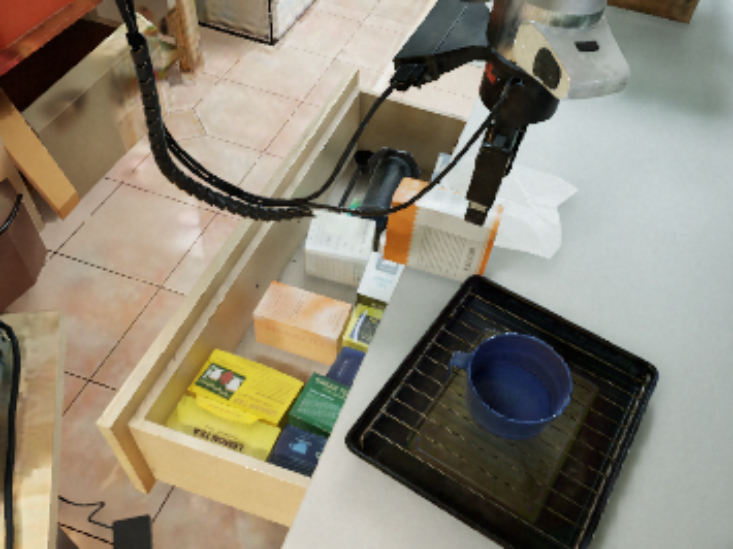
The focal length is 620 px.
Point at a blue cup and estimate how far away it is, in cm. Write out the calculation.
Pixel: (527, 376)
Edge pixels: (485, 339), (545, 429)
Apparent span = √((545 − 485)² + (429 − 339)²) = 108 px
Physical span ≈ 11.2 cm
Depth = focal length × physical span / apparent span = 620 × 11.2 / 108 = 64.3 cm
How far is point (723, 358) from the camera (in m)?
0.780
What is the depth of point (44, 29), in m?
1.781
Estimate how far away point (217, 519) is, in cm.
151.7
